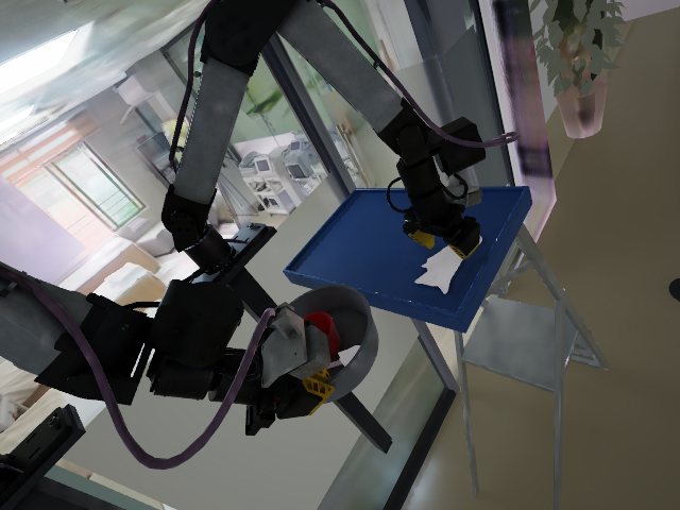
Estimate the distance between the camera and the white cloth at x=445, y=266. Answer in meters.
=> 0.67
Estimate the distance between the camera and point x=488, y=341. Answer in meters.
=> 1.47
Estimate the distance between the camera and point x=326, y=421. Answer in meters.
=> 1.47
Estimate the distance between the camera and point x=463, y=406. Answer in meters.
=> 1.57
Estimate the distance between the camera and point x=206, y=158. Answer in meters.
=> 0.50
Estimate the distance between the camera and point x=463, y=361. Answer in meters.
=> 1.48
